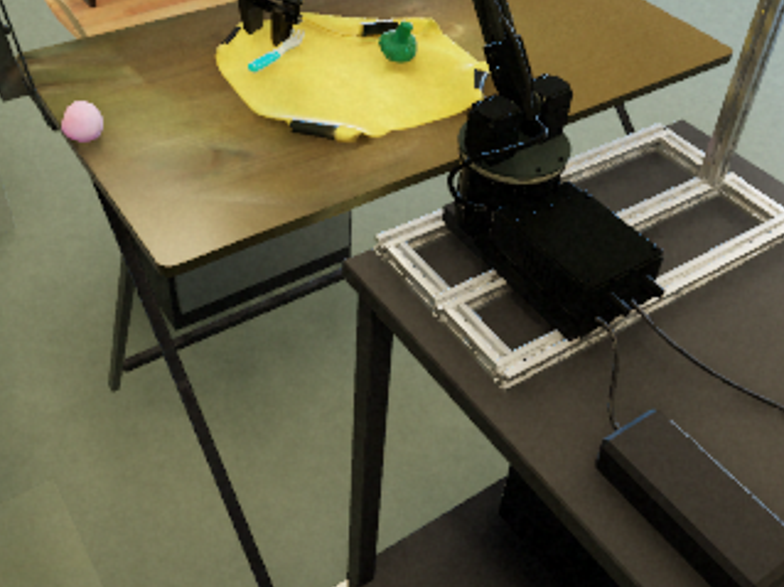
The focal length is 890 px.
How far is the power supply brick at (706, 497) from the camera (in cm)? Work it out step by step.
True size ≈ 6.6 cm
Endpoints: (664, 540), (731, 474)
Apparent size = √((731 - 664)² + (540 - 474)²) = 94 px
Distance = focal length × true size / apparent size = 890 × 6.6 / 94 = 62.5 cm
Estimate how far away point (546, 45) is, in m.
1.154
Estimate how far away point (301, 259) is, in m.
1.773
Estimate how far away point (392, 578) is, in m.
1.193
